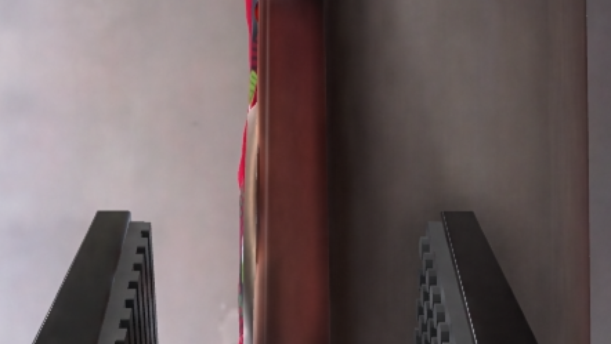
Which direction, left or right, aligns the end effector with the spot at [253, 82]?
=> Easy: left.
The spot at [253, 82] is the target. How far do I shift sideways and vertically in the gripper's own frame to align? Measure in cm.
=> It's 1.7 centimeters left and 13.3 centimeters down in the gripper's frame.
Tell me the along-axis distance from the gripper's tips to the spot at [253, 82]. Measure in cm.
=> The spot at [253, 82] is 38.5 centimeters ahead.
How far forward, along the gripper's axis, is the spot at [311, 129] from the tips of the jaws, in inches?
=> Approx. 0.4 inches.
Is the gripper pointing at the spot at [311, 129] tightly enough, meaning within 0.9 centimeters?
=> No.
